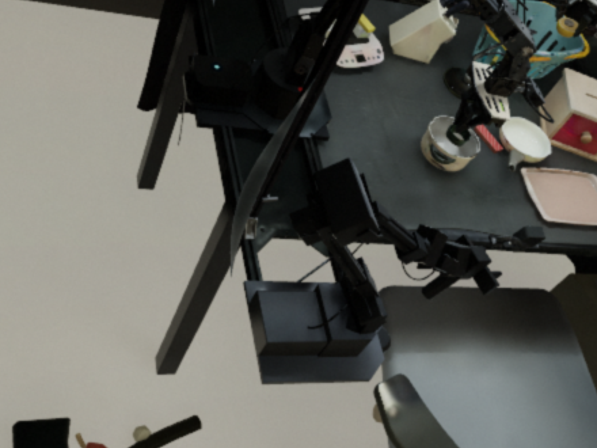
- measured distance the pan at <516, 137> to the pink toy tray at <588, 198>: 0.7 ft
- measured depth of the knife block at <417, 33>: 5.7 ft
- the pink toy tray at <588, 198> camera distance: 5.6 ft
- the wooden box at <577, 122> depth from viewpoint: 5.7 ft
